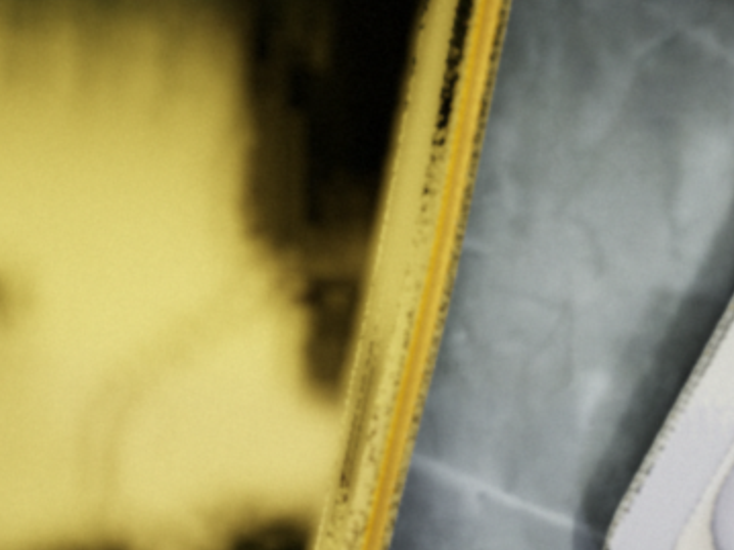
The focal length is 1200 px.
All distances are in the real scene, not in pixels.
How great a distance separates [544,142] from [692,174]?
0.022m

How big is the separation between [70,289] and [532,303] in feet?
0.225

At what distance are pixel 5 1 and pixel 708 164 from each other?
3.85 inches

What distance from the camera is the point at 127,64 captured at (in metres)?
0.161

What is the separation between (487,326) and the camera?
182mm

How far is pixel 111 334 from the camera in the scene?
0.182 metres

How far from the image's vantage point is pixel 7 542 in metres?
0.202

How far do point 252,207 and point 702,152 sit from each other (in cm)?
6.4

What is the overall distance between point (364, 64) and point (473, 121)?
20mm

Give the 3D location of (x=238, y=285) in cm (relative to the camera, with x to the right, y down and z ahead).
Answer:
(-1.9, 0.2, 17.7)

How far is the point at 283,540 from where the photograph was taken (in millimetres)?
201

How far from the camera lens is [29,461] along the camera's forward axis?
0.193 metres

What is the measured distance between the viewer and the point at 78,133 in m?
0.166

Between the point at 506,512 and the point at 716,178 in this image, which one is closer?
the point at 716,178

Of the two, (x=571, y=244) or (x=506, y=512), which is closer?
(x=571, y=244)

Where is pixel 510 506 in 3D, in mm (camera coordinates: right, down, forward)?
(24, 38, 199)

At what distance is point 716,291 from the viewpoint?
0.586 ft

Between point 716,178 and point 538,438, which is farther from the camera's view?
point 538,438

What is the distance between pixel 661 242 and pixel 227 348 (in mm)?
66

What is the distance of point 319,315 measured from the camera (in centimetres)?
18.0

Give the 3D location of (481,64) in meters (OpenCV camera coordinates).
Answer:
(0.014, -0.026, 0.149)
